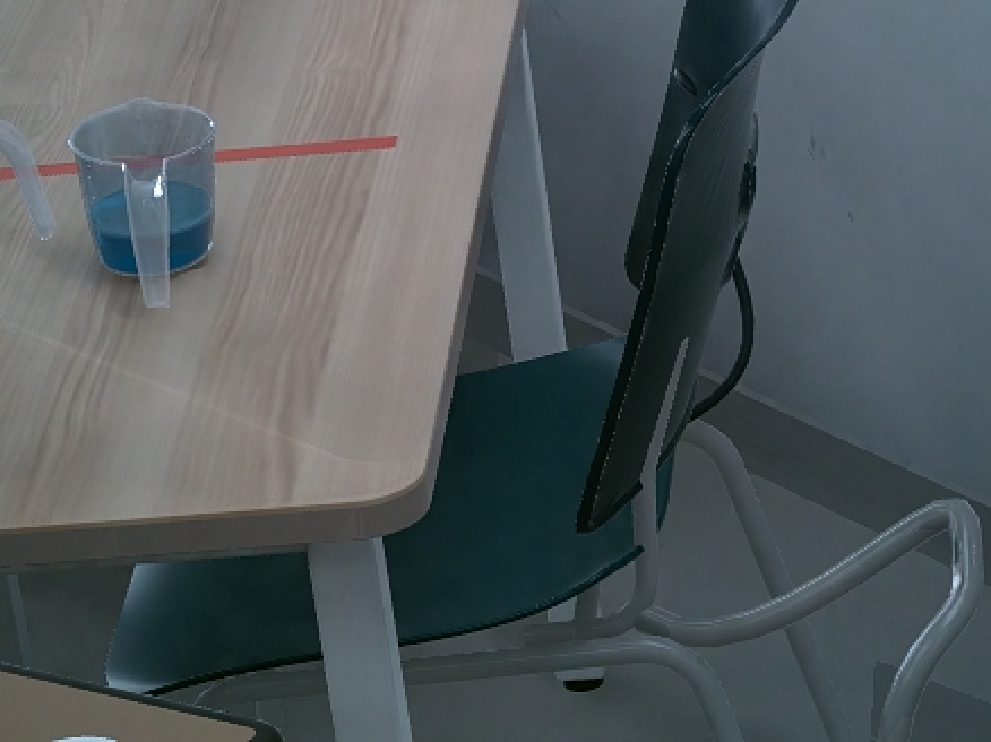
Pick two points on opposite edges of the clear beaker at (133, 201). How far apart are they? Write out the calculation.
Actual span ~ 8.2 cm
Opposite edges: (83, 200), (214, 204)
Apparent span = sqrt((214 - 83)**2 + (204 - 200)**2) = 131 px
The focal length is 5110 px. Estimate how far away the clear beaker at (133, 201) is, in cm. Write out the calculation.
Depth = focal length * actual span / apparent span = 5110 * 8.2 / 131 = 319.9 cm
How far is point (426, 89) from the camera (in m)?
3.480
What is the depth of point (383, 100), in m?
3.470
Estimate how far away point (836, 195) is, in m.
4.313
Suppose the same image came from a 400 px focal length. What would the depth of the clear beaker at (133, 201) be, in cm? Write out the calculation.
Depth = focal length * actual span / apparent span = 400 * 8.2 / 131 = 25.0 cm
